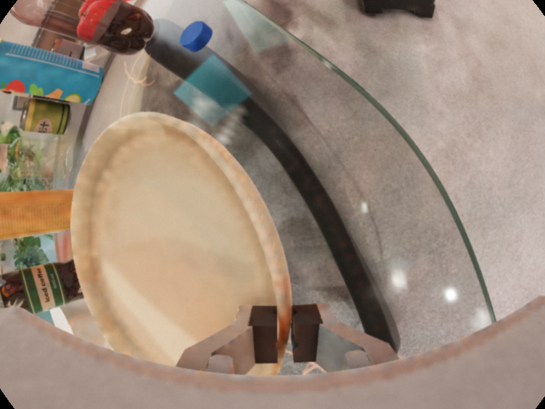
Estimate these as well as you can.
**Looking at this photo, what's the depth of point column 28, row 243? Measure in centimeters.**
82.3 cm from the camera.

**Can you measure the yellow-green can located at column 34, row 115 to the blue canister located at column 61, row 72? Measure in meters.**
About 0.158 m apart.

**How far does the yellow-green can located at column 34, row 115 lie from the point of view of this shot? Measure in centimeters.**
It's about 22.9 cm away.

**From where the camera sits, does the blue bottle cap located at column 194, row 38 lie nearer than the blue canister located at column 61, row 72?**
yes

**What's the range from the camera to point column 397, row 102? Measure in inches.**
I'd estimate 17.0 in.

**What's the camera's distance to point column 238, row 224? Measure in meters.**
I'd estimate 0.099 m.

